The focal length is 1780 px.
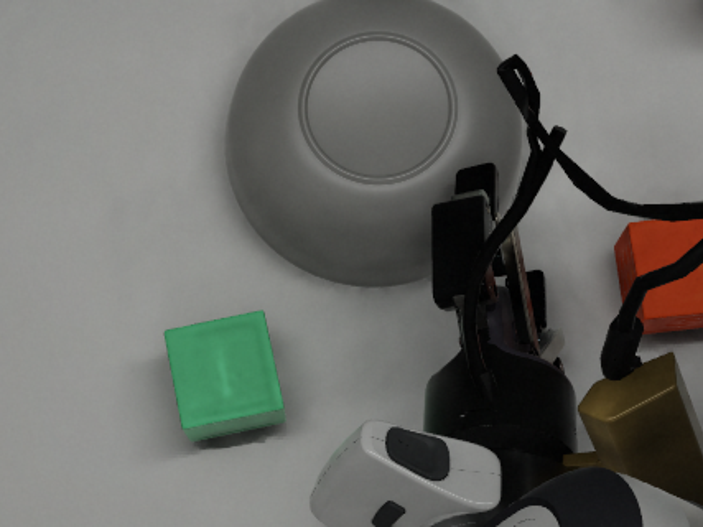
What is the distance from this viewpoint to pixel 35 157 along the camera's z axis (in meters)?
1.023

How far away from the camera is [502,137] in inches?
38.31

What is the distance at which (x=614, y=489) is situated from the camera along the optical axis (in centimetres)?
70.8

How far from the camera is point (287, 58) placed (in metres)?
0.970

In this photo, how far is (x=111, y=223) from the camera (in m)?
1.016

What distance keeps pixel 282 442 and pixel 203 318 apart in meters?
0.083

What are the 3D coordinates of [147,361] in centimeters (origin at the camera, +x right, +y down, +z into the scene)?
(-11.4, 5.5, 99.9)

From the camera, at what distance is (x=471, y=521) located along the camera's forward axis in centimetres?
80.1

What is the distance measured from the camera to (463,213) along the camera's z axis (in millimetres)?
878

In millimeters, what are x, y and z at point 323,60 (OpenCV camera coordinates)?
(-15, -110, 964)

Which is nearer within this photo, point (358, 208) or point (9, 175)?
point (358, 208)

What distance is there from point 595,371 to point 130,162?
290 millimetres

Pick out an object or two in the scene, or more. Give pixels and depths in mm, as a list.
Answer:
- green cube [206, 356]: 945 mm

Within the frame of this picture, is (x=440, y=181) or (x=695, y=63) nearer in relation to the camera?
(x=440, y=181)

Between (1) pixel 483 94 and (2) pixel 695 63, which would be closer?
(1) pixel 483 94

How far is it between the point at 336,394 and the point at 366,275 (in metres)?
0.069

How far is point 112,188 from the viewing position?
102.0 centimetres

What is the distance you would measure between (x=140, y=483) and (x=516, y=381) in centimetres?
24.4
